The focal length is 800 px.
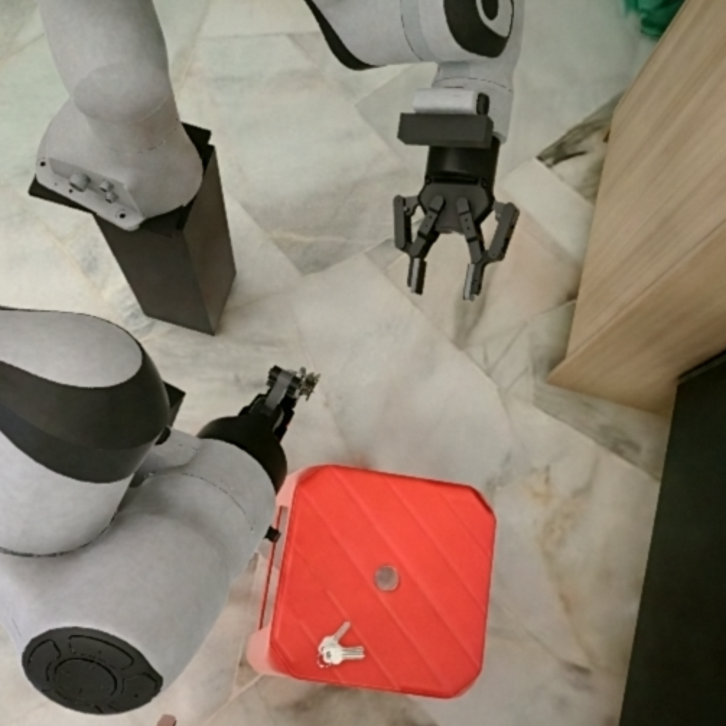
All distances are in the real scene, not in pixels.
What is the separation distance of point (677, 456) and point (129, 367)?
1.10 meters

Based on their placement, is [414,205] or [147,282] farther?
[147,282]

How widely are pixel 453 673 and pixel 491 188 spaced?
23.93 inches

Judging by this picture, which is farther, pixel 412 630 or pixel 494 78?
pixel 412 630

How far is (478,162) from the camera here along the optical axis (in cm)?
82.0

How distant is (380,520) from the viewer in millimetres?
1062

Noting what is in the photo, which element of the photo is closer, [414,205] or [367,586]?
[414,205]

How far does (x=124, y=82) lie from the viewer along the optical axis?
29.80 inches

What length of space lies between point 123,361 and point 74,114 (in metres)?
0.75

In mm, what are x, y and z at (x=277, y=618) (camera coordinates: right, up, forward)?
(-109, -327, 1016)

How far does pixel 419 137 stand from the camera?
79.2 cm

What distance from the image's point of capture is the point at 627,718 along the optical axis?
1199mm

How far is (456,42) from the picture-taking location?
74.9cm

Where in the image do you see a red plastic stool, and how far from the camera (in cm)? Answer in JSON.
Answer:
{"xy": [419, 641], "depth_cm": 102.3}

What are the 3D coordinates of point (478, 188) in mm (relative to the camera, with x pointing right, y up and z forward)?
(120, 181, 835)

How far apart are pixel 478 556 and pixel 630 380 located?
0.57m

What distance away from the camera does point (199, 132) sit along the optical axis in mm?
1150

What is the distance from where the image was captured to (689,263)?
104.1 centimetres
